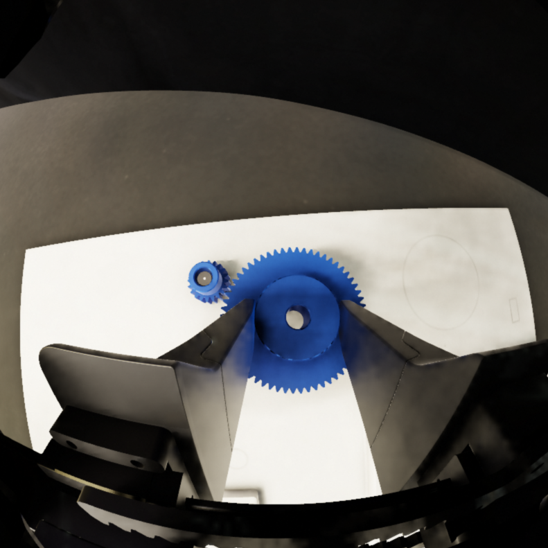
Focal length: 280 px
The large blue gear seen at 301,291 or the small blue gear seen at 220,274: which one is farther away from the camera?
The small blue gear.
From where this photo was taken, how far away is point 304,488? (in m)
Roughly 0.131 meters from the viewpoint.
What's the camera's distance to point 116,240? (in m)
Looks like 0.162 meters.
Which has more distance from the camera: point 227,155 or point 420,400?
Point 227,155 is more distant.
Camera-to-point 91,219 range? (in m)
I'd say 0.172 meters.
Looking at this photo, what's the depth of point 543,241? (in m)
Its depth is about 0.174 meters.
